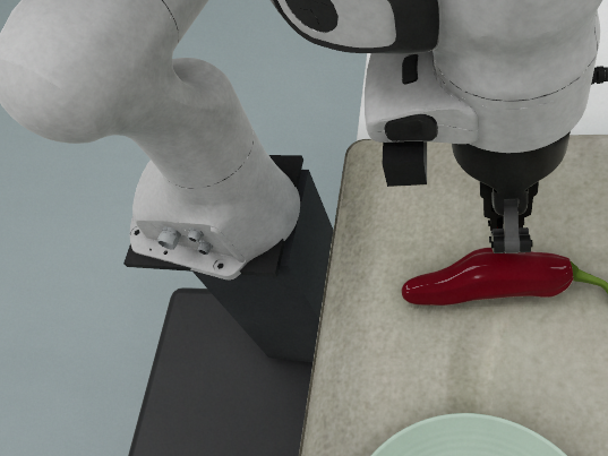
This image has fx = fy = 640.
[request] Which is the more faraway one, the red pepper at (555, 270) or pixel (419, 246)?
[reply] Pixel (419, 246), by depth.
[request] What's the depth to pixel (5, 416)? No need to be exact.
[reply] It's about 154 centimetres away.
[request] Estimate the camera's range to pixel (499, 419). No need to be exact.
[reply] Around 48 centimetres.
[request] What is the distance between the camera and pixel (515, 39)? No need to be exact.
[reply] 29 centimetres from the camera.
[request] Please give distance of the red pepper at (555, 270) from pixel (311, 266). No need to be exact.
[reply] About 39 centimetres.
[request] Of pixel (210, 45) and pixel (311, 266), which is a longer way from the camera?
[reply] Pixel (210, 45) is the more distant one.
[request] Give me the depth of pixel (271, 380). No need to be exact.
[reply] Depth: 110 centimetres.
